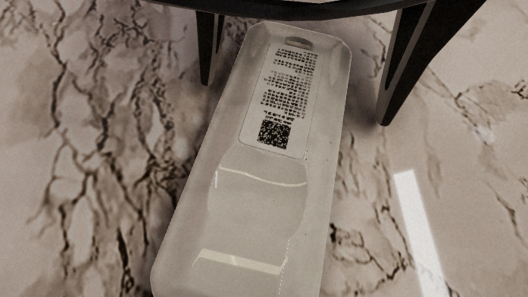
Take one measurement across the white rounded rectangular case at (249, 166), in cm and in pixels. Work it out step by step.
Actual span ≈ 5.1 cm
Opposite edges: (195, 159), (334, 178)
Span in pixels = √((334 - 195)² + (178 - 159)²) = 140 px
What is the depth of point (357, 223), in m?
0.160
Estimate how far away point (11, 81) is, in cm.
19.5
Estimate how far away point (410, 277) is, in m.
0.148
